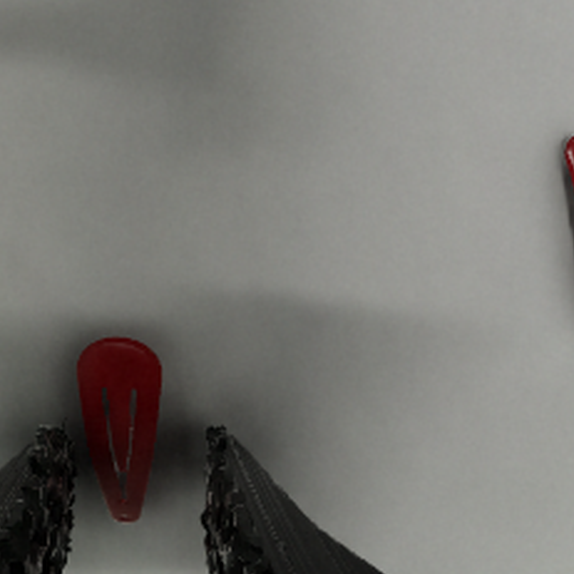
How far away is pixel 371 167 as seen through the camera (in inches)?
3.05

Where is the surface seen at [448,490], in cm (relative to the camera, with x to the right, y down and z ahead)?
(3.7, 4.5, 11.9)

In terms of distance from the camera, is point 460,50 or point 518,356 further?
point 518,356

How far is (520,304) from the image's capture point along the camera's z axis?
9.6cm

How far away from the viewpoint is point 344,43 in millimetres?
68

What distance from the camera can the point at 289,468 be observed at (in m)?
0.104

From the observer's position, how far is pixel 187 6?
6.2 centimetres

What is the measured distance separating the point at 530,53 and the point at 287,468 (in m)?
0.082

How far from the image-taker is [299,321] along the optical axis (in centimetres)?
8.7

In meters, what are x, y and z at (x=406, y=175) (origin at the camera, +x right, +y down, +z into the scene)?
(0.017, -0.016, 0.079)

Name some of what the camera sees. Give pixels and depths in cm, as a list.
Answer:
- red hair clip [127,371]: 8.1 cm

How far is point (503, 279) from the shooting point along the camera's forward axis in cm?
9.3

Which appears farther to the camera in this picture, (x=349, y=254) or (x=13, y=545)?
(x=349, y=254)

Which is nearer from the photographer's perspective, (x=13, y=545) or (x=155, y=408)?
(x=13, y=545)

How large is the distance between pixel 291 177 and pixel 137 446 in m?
0.049

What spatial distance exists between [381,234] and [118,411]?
0.048 metres

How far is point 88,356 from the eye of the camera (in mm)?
80
